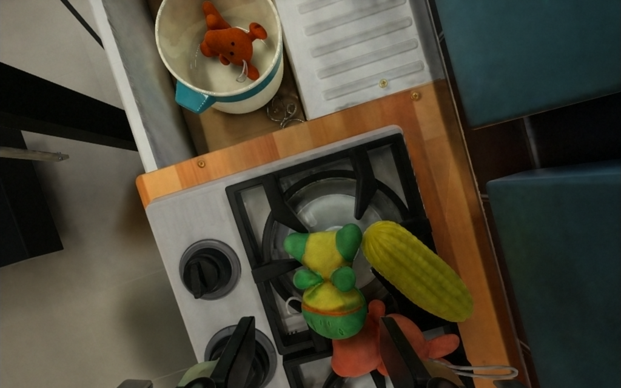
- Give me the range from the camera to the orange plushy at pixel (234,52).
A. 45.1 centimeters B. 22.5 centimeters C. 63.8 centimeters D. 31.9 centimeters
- B
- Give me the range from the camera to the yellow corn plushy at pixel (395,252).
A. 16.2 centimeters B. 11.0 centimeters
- B
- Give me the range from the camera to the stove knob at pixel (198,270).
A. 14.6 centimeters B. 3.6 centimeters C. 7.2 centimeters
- A
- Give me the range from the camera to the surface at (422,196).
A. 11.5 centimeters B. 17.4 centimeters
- B
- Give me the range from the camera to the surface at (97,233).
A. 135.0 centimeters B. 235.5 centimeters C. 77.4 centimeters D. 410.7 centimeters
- C
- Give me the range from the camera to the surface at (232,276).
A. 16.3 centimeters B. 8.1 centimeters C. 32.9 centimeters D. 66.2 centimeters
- A
